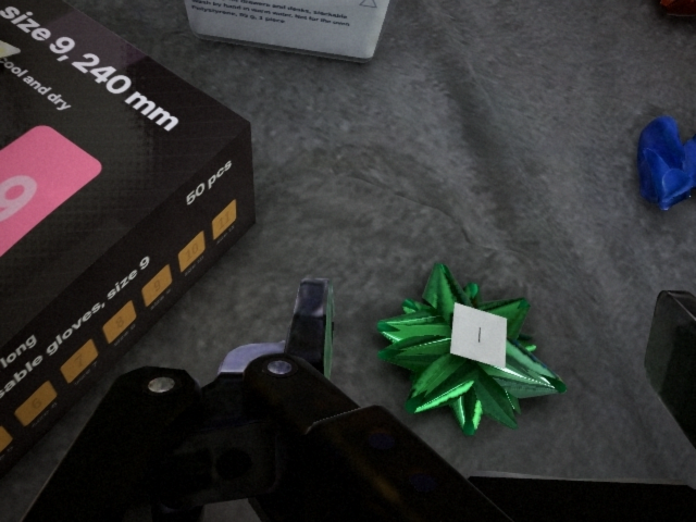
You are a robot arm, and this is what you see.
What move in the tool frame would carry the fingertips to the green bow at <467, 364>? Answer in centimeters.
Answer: You'd move 0.5 cm right, 4.7 cm down and 5.8 cm forward.
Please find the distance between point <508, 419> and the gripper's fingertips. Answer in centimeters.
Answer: 8.7 cm from the fingertips.
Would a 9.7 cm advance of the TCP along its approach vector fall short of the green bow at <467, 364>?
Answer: No.
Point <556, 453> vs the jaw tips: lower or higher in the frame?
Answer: Point <556, 453> is lower in the frame.
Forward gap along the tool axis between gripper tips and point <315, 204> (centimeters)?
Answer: I'd say 11.5 cm.
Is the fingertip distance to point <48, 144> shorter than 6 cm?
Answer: No.
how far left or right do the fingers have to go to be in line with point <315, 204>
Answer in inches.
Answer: From here, 1.9 in left.
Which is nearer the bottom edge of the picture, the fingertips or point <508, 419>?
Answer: Point <508, 419> is nearer the bottom of the picture than the fingertips.
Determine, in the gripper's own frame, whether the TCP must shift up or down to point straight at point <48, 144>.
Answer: In the gripper's frame, pointing straight at point <48, 144> requires the gripper to move up.
